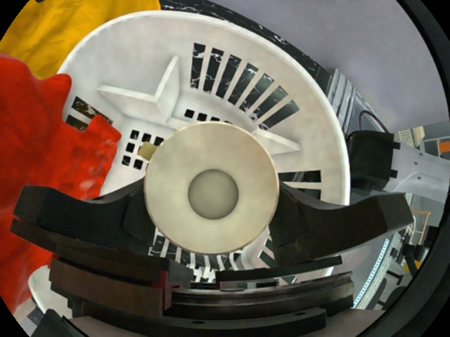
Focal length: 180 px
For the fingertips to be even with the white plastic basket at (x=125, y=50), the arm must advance 0.13 m.
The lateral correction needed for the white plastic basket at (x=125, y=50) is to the left.
